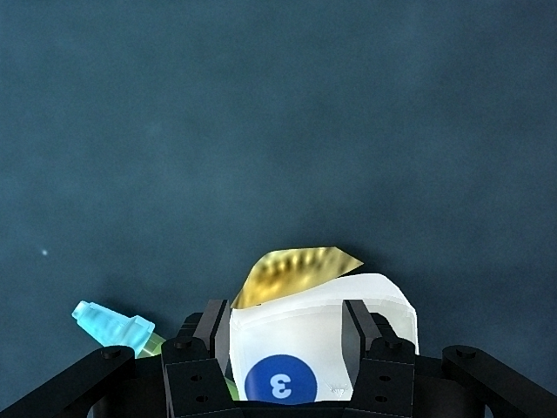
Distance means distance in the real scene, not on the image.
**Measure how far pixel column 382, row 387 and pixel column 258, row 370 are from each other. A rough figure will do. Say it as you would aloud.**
Six inches.

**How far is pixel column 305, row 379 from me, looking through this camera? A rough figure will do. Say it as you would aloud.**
Ten inches.

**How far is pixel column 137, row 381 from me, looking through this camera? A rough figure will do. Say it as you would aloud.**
Five inches.

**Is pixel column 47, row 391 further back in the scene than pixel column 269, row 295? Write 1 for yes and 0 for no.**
0

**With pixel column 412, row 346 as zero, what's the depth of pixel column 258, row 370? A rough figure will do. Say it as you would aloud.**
Four inches.

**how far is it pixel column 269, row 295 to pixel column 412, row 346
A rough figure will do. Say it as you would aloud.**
Five inches.

